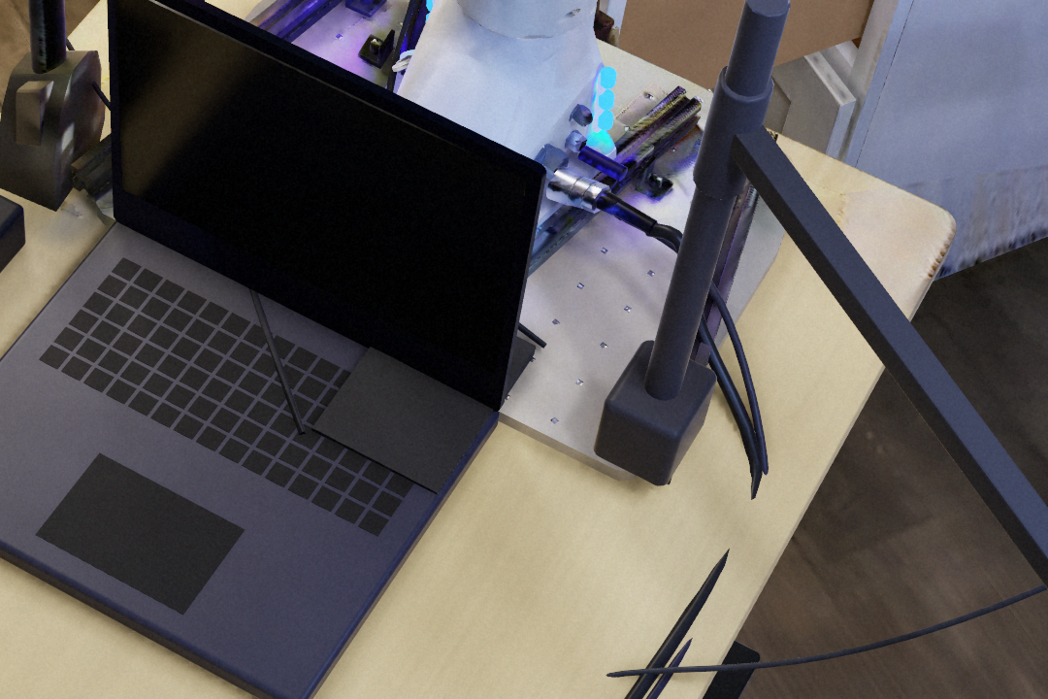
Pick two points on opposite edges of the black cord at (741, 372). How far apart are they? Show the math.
Real span ≈ 13.4 cm
Opposite edges: (716, 287), (767, 458)
Span in pixels = √((767 - 716)² + (458 - 287)²) = 178 px
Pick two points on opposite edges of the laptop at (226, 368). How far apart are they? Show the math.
Real span ≈ 40.5 cm
Opposite edges: (107, 616), (366, 79)
Span in pixels = √((366 - 107)² + (616 - 79)²) = 596 px
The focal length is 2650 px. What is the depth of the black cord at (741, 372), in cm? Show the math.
Distance from the camera = focal length × real span / span in pixels = 2650 × 13.4 / 178 = 199.5 cm
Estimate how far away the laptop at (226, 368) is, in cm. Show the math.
Distance from the camera = focal length × real span / span in pixels = 2650 × 40.5 / 596 = 180.1 cm
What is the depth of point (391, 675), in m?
1.80
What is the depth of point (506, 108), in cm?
193.1
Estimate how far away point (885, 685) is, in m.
2.69
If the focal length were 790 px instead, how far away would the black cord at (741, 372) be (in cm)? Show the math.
Distance from the camera = focal length × real span / span in pixels = 790 × 13.4 / 178 = 59.5 cm
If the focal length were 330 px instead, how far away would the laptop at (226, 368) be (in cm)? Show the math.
Distance from the camera = focal length × real span / span in pixels = 330 × 40.5 / 596 = 22.4 cm
